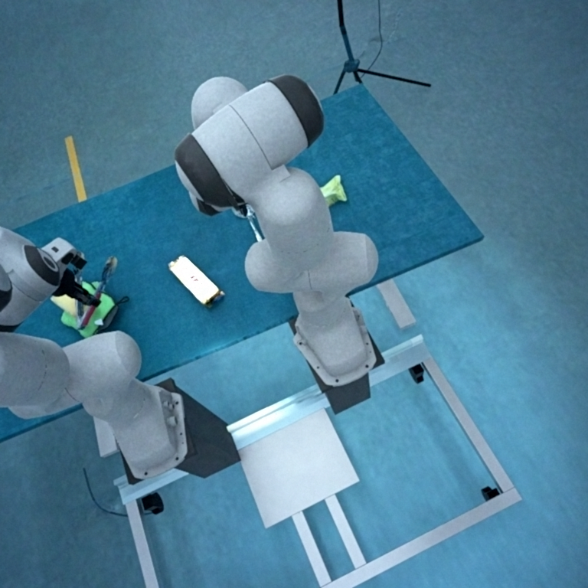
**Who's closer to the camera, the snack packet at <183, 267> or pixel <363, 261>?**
Pixel <363, 261> sits closer.

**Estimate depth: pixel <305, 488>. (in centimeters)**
Close to 165 cm.

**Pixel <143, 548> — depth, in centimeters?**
Maybe 165 cm.

